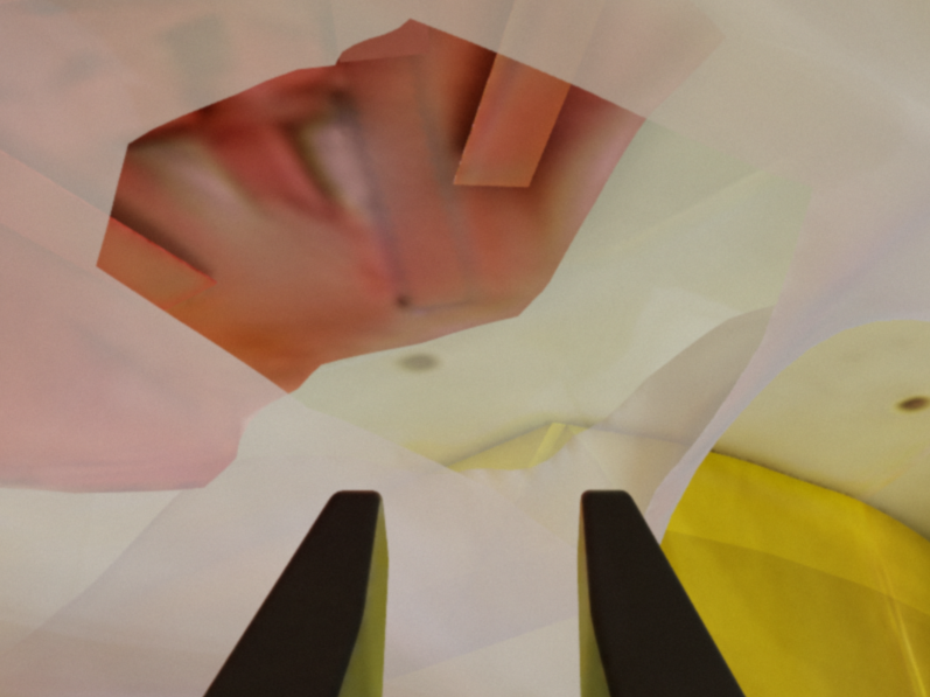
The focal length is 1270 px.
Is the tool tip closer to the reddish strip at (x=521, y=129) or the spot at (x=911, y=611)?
The reddish strip at (x=521, y=129).
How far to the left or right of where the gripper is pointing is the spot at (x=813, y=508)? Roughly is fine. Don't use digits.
Three inches right.
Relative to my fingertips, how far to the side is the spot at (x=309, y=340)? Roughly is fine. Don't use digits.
One inch left.
